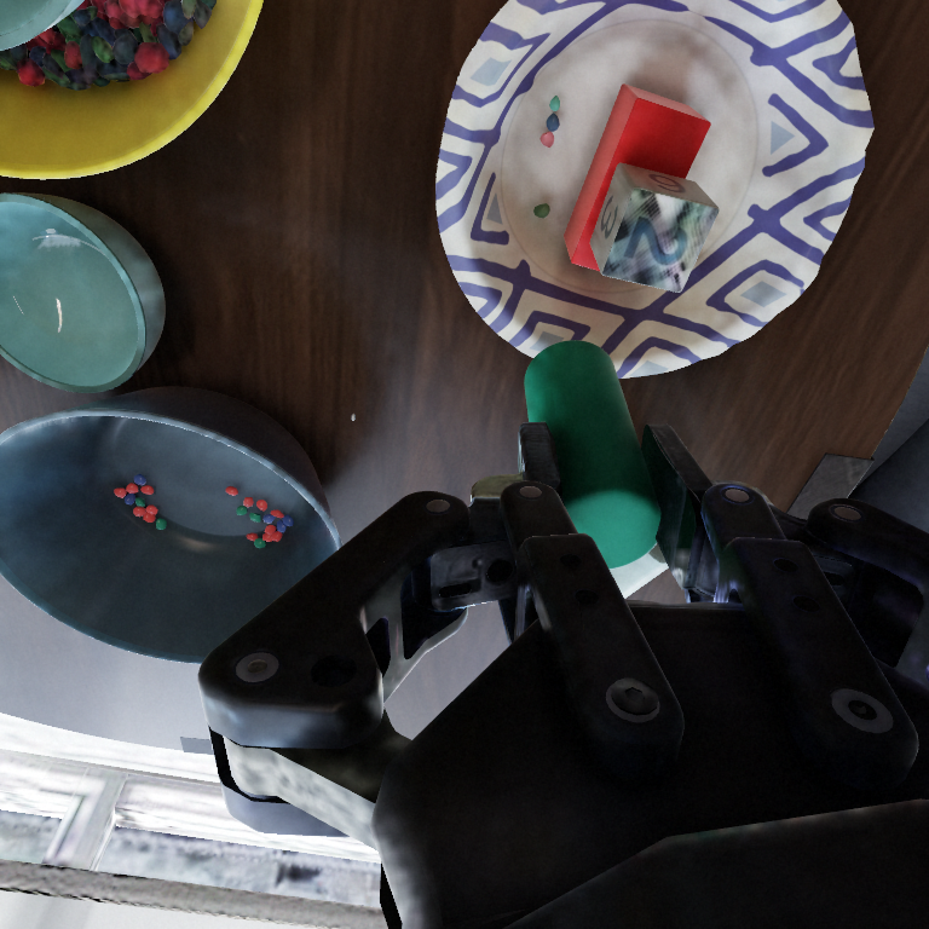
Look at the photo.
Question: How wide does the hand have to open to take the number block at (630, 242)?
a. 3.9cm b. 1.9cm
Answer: a

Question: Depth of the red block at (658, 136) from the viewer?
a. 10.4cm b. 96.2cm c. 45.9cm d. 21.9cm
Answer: d

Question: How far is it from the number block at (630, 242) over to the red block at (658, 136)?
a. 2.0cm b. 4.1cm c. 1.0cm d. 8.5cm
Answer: b

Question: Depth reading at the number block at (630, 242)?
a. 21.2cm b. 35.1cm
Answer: a

